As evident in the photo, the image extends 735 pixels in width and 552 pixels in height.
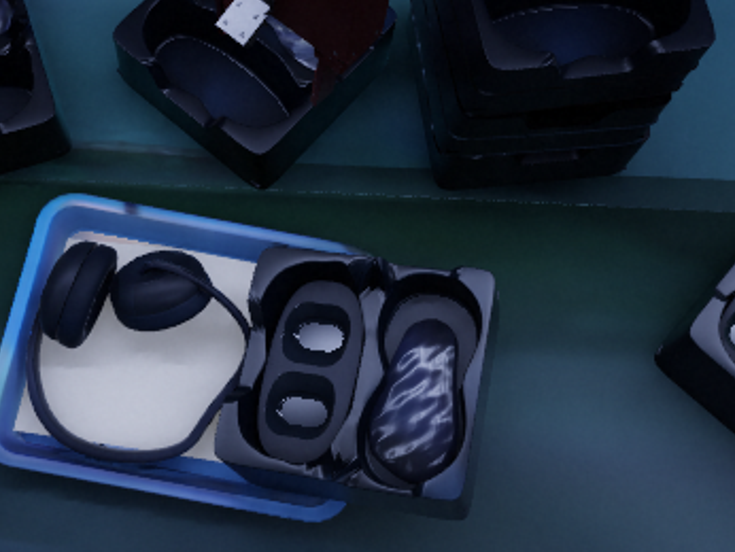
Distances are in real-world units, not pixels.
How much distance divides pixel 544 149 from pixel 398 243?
0.546ft

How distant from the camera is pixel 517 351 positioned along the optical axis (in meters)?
1.015

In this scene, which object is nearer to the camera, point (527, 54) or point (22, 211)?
point (527, 54)

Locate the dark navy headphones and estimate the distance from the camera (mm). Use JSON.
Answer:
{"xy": [75, 302], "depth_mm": 896}

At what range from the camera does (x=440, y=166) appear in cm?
103.3

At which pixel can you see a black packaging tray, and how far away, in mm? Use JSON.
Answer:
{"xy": [451, 497], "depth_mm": 819}

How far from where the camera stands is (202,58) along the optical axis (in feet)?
3.468

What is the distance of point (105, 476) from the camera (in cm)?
90.1

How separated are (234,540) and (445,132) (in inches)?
16.06

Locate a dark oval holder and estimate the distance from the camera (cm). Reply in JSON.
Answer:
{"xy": [304, 338], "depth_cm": 93.7}

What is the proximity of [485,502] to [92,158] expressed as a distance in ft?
1.637

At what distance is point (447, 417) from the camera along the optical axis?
88.0 centimetres

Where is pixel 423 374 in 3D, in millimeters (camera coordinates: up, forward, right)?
(-83, 893, 47)

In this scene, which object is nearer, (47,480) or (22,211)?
(47,480)

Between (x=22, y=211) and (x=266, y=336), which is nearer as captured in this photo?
(x=266, y=336)

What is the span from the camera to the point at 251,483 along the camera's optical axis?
92.9 centimetres

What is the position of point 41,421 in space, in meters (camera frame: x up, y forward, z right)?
(-0.127, 0.910, -0.284)

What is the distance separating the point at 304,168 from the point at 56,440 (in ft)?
1.157

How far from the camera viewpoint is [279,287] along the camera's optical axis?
3.047ft

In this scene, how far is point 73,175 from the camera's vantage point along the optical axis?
3.338ft
